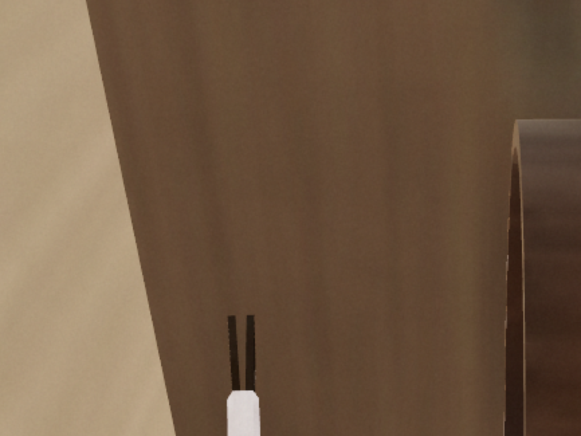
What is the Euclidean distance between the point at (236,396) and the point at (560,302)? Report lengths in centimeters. 3.9 cm
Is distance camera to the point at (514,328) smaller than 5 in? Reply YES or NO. NO
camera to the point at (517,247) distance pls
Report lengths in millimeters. 190 mm
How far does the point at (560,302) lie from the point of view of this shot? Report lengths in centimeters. 11.0 cm
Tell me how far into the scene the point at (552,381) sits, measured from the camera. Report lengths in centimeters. 10.6 cm
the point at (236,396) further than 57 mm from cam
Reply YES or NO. YES
